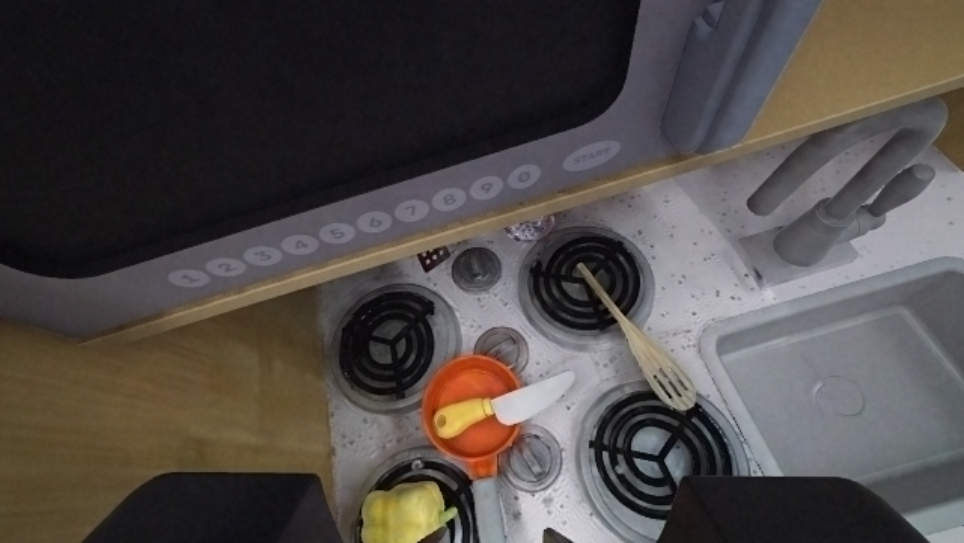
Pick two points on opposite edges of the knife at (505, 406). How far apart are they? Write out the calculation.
True span ≈ 12.0 cm
Edge pixels: (434, 427), (569, 388)
Span in the image = √((569 − 434)² + (427 − 388)²) = 141 px
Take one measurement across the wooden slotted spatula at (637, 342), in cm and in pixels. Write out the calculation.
True span ≈ 15.6 cm
Edge pixels: (576, 265), (690, 408)
Span in the image = √((690 − 576)² + (408 − 265)²) = 183 px
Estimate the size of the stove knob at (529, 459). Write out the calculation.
True span ≈ 3.7 cm
Edge pixels: (509, 459), (552, 459)
Span in the image = 552 − 509 = 43 px
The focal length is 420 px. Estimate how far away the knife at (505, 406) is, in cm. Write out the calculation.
Distance from the camera = focal length × true span / span in the image = 420 × 12.0 / 141 = 35.7 cm
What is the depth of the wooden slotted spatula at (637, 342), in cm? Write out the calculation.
Distance from the camera = focal length × true span / span in the image = 420 × 15.6 / 183 = 35.8 cm
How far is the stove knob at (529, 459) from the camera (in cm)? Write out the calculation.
Distance from the camera = focal length × true span / span in the image = 420 × 3.7 / 43 = 36.1 cm
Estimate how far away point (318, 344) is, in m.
0.43
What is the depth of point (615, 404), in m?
0.35
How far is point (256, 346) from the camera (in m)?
0.33
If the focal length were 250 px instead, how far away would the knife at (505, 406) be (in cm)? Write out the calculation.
Distance from the camera = focal length × true span / span in the image = 250 × 12.0 / 141 = 21.3 cm
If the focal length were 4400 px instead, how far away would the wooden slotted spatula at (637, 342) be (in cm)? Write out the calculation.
Distance from the camera = focal length × true span / span in the image = 4400 × 15.6 / 183 = 375.1 cm
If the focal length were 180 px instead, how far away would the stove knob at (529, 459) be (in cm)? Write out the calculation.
Distance from the camera = focal length × true span / span in the image = 180 × 3.7 / 43 = 15.5 cm
